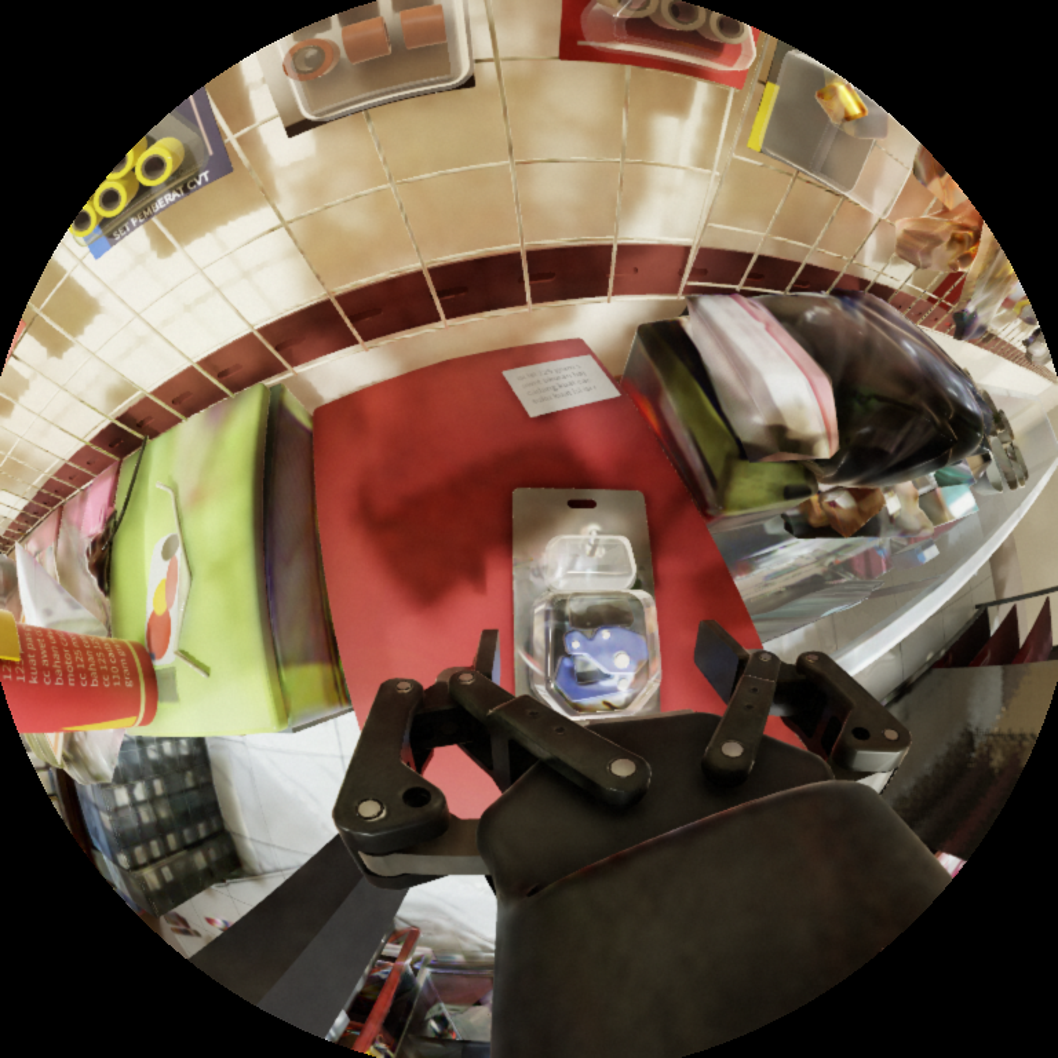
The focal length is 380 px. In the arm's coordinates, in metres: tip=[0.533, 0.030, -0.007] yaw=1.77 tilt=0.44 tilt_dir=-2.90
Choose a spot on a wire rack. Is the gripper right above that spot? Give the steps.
Wire rack: at (695, 250)
Going straight down, the gripper lands at: (594, 632)
Offset right in the picture ≈ 0.067 m
Offset up in the picture ≈ 0.196 m
Picture right, in the arm's axes = (cos(yaw), sin(yaw)) = (cos(1.77), sin(1.77)) = (-0.198, 0.980)
Picture up, in the arm's axes = (-sin(yaw), cos(yaw)) = (-0.980, -0.198)
Move = offset right × picture right + offset up × picture up = 0.067 × (-0.198, 0.980) + 0.196 × (-0.980, -0.198) = (-0.205, 0.027) m
Goal = tip + move = (0.533, 0.030) + (-0.205, 0.027) = (0.328, 0.057) m
Length of the move = √((-0.205)² + 0.027²) = 0.207 m
Lined up (within 0.02 m)? 0.207 ≥ 0.02, so no
